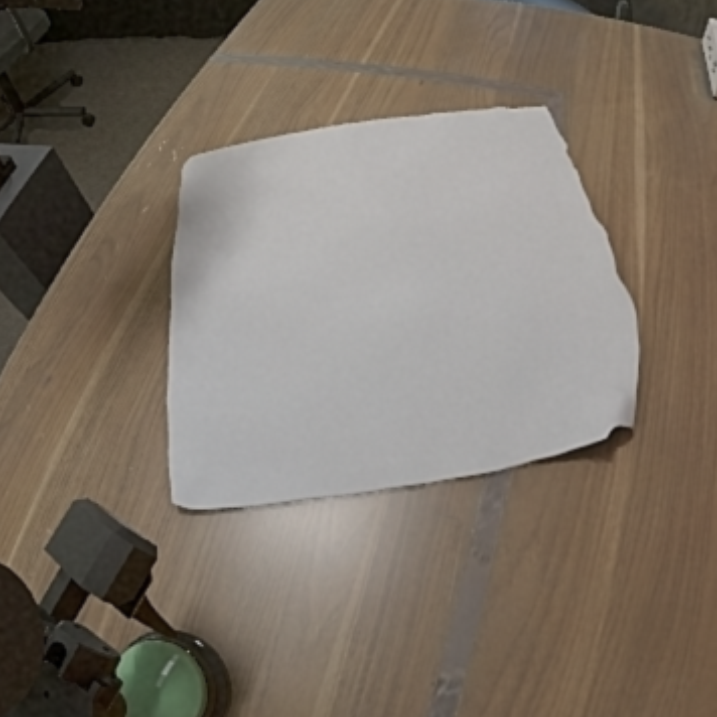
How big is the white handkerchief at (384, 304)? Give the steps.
True size ≈ 40.0 cm
Opposite edges: (169, 330), (618, 276)
Size in the image = sqrt((618 - 169)^2 + (330 - 276)^2) = 452 px
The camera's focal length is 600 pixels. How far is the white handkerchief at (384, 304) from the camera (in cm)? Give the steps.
Distance = focal length * true size / size in the image = 600 * 40.0 / 452 = 53.1 cm
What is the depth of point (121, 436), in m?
0.46
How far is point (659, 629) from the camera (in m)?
0.35
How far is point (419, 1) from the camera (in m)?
0.79
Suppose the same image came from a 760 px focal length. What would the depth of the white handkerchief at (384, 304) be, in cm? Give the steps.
Distance = focal length * true size / size in the image = 760 * 40.0 / 452 = 67.3 cm
